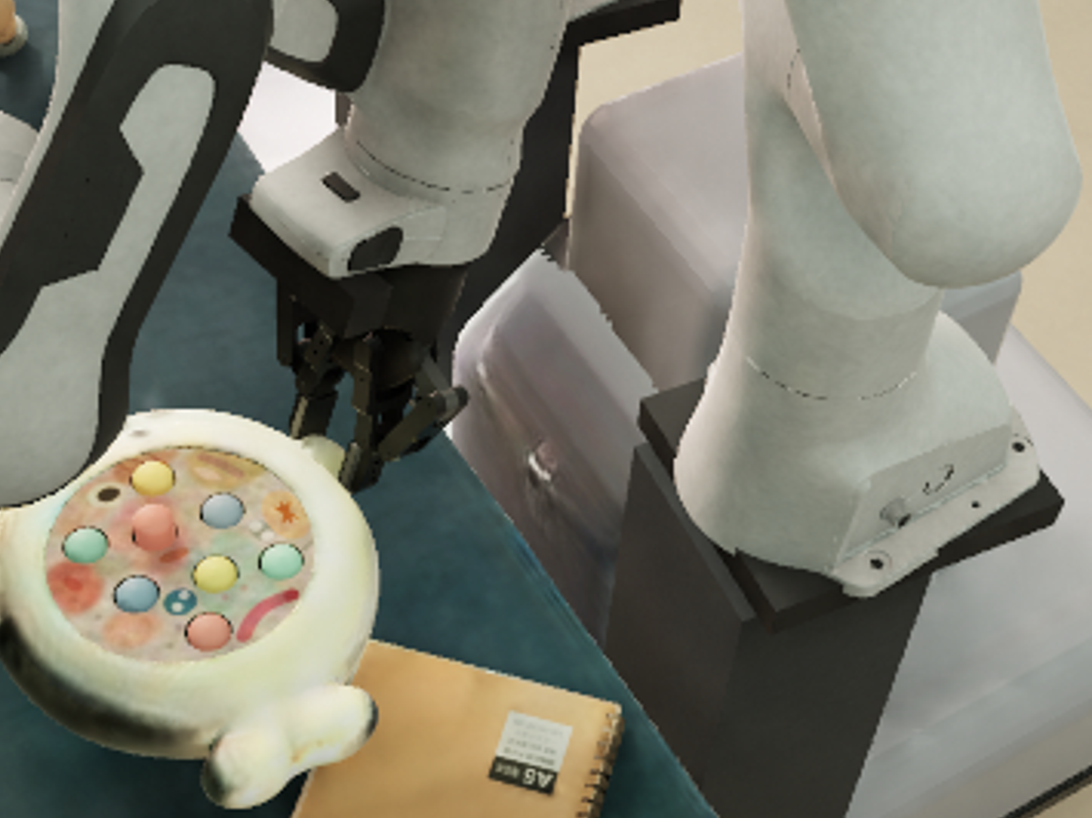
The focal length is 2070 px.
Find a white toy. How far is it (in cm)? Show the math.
Pixel: (186, 518)
Edges: (27, 696), (365, 521)
Size in the image = sqrt((365 - 27)^2 + (696 - 521)^2) = 381 px
True size: about 19.3 cm
Distance from the camera = focal length * true size / size in the image = 2070 * 19.3 / 381 = 104.9 cm
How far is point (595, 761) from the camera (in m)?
1.13
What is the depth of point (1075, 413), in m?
1.84
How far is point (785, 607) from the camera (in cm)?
118.4
